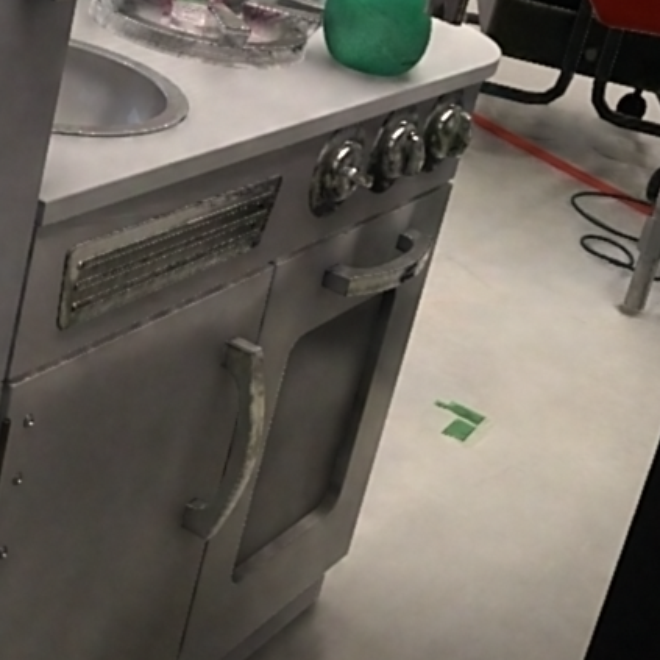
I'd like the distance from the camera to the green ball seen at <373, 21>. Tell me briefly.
37.7 inches, roughly.
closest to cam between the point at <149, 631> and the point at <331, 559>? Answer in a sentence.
The point at <149, 631> is closest.
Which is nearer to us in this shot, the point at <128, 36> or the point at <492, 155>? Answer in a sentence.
The point at <128, 36> is closer.
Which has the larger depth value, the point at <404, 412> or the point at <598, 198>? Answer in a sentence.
That would be the point at <598, 198>.
